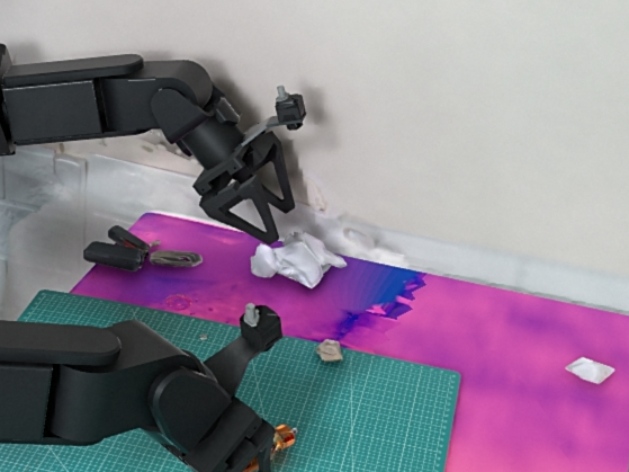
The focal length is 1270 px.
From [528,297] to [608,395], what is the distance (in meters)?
0.192

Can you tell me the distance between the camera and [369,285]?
4.682ft

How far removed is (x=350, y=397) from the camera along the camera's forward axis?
47.94 inches

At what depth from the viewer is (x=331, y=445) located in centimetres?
114.5

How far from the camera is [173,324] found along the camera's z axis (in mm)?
1291

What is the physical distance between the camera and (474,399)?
1251mm

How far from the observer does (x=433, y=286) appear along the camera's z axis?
1443 millimetres

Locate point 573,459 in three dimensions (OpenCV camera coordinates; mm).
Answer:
(239, 207, 1183)

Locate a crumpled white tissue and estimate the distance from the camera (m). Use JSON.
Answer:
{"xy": [293, 259], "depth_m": 1.404}

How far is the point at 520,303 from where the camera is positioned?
1.434m

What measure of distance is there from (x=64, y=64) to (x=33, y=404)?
57.7cm

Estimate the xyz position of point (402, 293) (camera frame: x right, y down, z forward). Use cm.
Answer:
(9.7, 6.4, 142.0)

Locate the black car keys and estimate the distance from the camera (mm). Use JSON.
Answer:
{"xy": [126, 256], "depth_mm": 1393}

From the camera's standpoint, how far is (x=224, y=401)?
0.969 m
